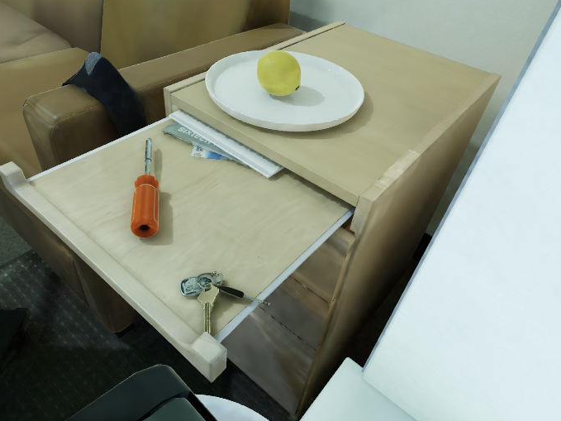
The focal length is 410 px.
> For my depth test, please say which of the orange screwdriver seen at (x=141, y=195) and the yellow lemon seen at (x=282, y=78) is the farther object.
The yellow lemon
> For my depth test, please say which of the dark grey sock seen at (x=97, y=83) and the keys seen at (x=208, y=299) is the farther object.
The dark grey sock
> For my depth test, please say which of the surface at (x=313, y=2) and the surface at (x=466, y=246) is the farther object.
The surface at (x=313, y=2)
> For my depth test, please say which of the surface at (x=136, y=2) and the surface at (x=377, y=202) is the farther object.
The surface at (x=136, y=2)
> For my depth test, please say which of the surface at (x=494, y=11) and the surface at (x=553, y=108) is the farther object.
The surface at (x=494, y=11)
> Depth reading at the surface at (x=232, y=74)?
70.5 cm
